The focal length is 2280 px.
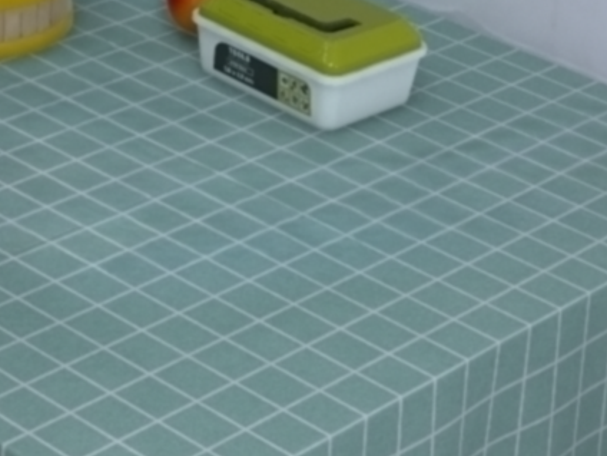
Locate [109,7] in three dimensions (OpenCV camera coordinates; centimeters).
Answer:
(-19.1, -21.6, 223.8)

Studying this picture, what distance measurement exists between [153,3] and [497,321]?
2.125ft

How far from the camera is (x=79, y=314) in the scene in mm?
1715

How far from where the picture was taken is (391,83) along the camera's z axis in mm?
2064

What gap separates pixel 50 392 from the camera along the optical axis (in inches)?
63.68

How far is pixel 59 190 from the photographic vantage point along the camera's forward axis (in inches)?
74.39

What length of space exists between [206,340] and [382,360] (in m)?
0.131

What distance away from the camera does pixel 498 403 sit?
1771mm

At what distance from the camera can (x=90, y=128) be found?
6.551 feet

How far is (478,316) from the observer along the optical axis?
5.802 feet

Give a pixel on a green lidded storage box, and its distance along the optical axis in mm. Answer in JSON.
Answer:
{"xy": [328, 62], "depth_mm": 1998}

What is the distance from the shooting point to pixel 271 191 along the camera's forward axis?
1.922 m

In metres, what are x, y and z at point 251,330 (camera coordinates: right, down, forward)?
(-0.039, 0.077, 1.718)
